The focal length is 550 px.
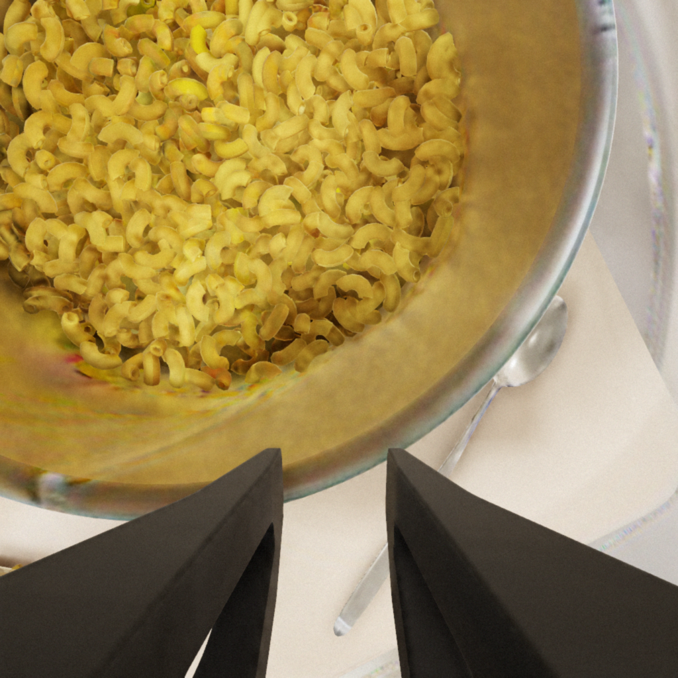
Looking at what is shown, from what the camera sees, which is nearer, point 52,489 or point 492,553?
point 492,553

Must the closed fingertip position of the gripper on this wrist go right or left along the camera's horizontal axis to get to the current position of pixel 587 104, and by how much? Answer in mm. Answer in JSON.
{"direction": "right", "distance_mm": 58}

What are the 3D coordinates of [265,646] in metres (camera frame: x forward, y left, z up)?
(0.085, 0.011, -0.047)

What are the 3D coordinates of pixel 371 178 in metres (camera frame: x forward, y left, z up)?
(0.202, -0.012, 0.059)

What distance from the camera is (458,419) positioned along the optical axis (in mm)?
240

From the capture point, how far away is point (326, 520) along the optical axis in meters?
0.24

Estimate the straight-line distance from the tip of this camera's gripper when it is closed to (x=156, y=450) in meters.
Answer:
0.06

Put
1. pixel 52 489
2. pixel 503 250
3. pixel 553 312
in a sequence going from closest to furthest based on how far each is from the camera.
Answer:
pixel 52 489 < pixel 503 250 < pixel 553 312

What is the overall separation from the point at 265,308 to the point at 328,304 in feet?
0.09

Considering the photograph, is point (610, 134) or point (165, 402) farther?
point (165, 402)

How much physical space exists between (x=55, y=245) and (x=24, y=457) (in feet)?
0.31

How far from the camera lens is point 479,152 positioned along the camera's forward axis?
0.595 feet

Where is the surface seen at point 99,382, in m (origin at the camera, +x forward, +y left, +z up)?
(0.185, 0.080, -0.015)

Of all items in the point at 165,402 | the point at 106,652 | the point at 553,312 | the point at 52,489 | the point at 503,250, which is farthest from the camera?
the point at 553,312

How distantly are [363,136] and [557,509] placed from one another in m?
0.18

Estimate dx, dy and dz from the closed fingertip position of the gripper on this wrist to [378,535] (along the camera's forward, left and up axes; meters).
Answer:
(0.132, -0.018, -0.058)

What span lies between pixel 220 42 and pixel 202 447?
0.465 feet

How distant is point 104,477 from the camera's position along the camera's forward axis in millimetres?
126

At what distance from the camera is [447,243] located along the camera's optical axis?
19.2cm

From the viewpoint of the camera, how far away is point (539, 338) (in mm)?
238

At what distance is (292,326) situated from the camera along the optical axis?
209 millimetres

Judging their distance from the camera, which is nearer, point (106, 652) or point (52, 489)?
point (106, 652)

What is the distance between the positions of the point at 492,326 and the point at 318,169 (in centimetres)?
10.3

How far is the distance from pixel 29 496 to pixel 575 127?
0.489ft

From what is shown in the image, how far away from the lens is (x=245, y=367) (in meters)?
0.21

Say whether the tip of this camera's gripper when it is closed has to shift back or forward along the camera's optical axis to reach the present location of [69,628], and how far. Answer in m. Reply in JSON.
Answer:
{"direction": "back", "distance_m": 0.070}

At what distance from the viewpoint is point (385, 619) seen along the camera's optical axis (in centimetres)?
23.7
